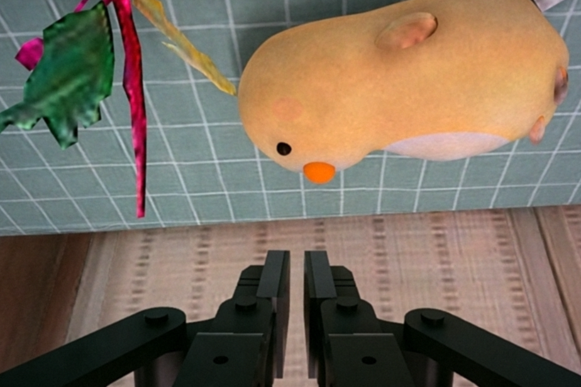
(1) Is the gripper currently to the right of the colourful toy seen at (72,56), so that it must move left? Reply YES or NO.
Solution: YES
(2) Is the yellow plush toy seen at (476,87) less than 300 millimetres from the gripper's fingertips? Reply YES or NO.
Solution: YES
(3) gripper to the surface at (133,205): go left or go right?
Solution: Left
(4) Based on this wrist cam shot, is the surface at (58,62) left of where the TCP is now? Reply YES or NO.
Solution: YES
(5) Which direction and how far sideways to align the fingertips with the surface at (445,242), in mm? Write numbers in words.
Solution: One hundred fifty-two millimetres right
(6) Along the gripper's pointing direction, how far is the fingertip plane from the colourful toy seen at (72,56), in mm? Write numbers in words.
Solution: One hundred forty-two millimetres
